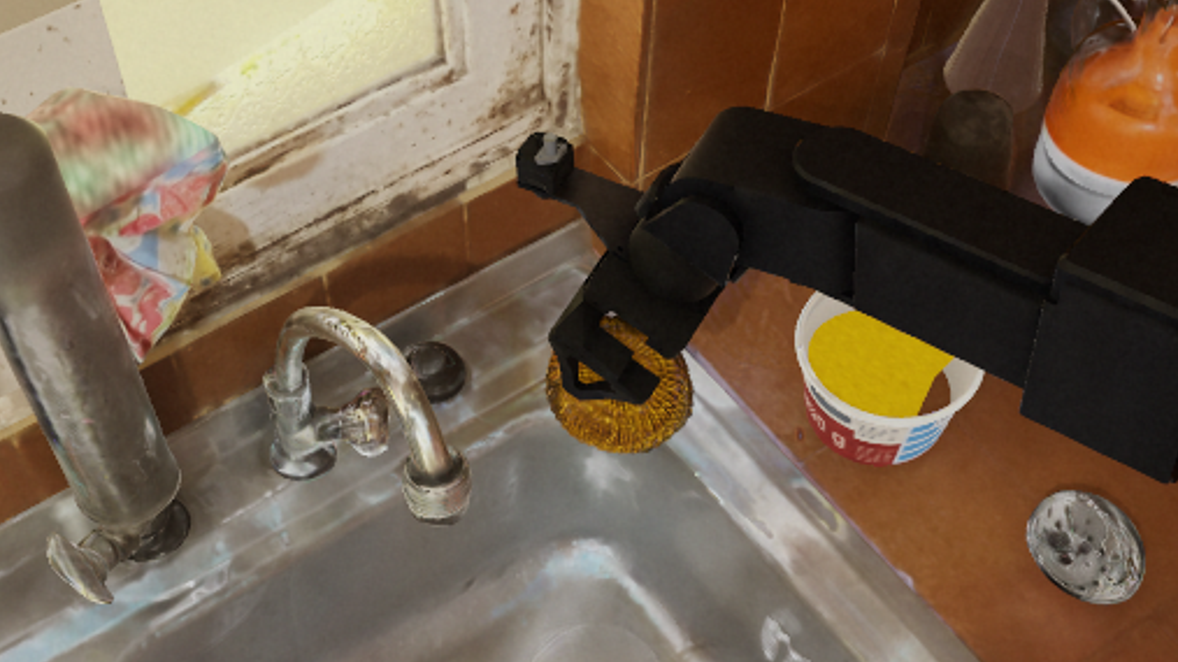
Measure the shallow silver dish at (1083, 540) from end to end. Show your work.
Actual span ≈ 7.3 cm
Edges: (1029, 518), (1143, 574)
Span in the image = √((1143 − 1029)² + (574 − 518)²) = 127 px
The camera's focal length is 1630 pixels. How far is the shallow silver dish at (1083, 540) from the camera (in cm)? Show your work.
Distance from the camera = focal length × actual span / span in the image = 1630 × 7.3 / 127 = 93.7 cm
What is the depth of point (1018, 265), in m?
0.741
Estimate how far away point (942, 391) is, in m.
1.032
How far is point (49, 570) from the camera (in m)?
0.981
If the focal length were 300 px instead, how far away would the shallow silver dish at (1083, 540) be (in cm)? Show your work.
Distance from the camera = focal length × actual span / span in the image = 300 × 7.3 / 127 = 17.2 cm
